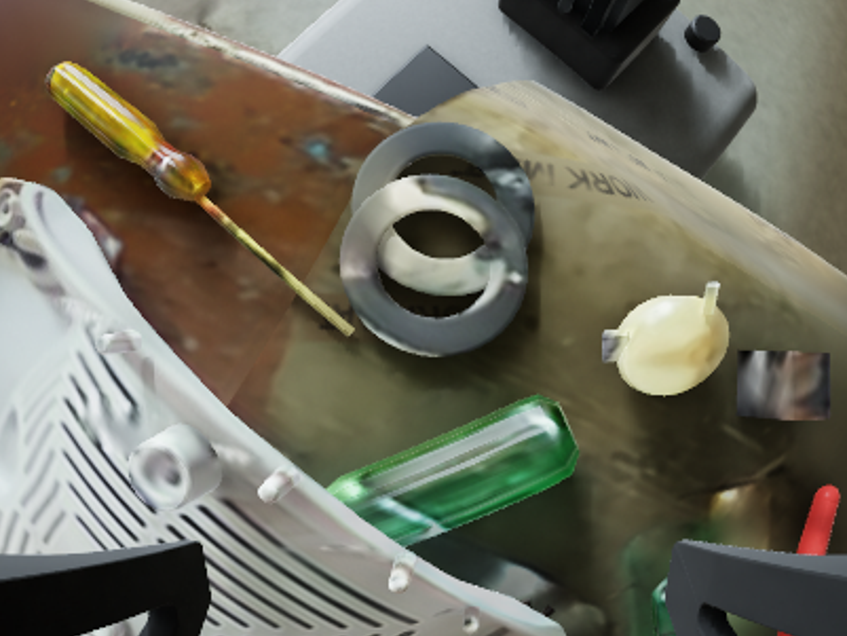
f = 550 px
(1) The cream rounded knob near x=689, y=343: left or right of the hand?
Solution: Right.
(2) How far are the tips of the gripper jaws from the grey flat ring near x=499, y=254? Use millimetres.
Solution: 122 mm.
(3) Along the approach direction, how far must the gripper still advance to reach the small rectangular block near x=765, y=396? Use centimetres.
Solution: 8.3 cm.
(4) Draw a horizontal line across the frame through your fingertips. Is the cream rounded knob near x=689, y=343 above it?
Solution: Yes.
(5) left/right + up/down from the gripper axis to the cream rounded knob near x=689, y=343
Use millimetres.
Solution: Right: 79 mm, up: 32 mm.
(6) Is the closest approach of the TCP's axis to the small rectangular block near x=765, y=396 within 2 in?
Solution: No.
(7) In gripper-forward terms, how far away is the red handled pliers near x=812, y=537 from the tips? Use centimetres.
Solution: 8.4 cm.
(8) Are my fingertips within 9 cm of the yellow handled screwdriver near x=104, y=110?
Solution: No.
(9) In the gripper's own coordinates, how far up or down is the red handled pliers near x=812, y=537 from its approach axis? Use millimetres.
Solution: Down: 59 mm.
